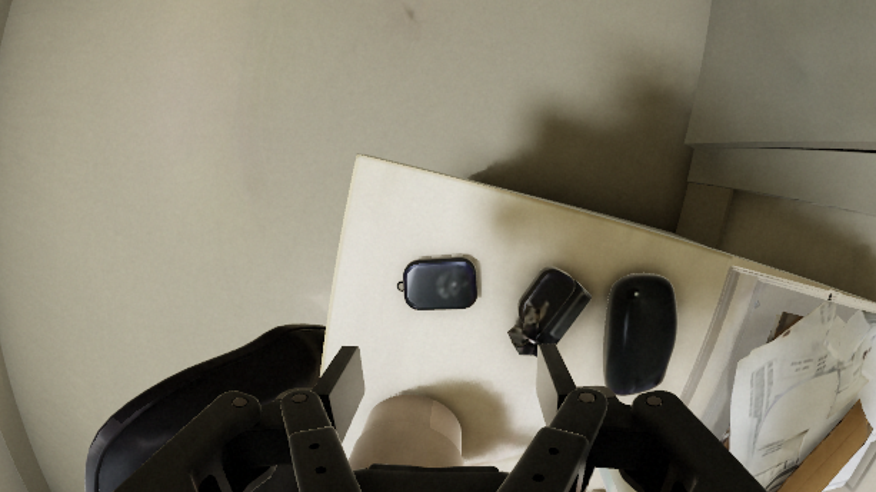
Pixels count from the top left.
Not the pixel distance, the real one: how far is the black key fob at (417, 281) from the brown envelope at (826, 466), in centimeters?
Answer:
about 51.2 cm
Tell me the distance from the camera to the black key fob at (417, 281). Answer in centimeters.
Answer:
about 29.9 cm
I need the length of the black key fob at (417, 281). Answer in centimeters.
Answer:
about 6.0 cm
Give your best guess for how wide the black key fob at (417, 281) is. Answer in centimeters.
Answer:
about 4.0 cm
